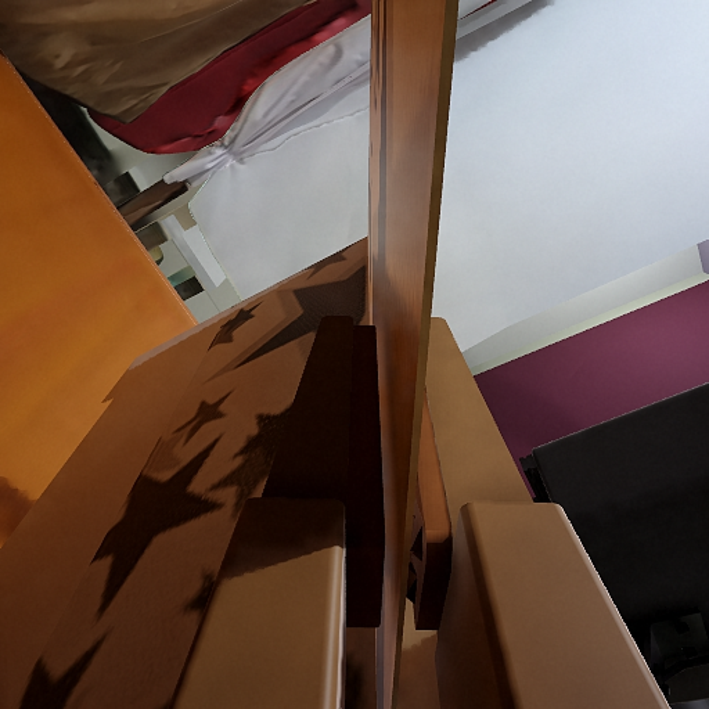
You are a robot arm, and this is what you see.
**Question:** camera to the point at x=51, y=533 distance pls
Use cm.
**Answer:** Looks like 19.1 cm.

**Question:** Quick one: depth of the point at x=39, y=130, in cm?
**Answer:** It's 59.4 cm away.

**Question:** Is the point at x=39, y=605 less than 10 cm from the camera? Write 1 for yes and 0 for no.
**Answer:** 0

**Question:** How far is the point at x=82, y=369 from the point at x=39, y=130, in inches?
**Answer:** They're about 12.5 in apart.

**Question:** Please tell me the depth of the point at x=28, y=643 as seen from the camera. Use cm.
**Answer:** That's 14.2 cm.

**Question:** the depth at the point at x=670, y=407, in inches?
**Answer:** It's 6.8 in away.

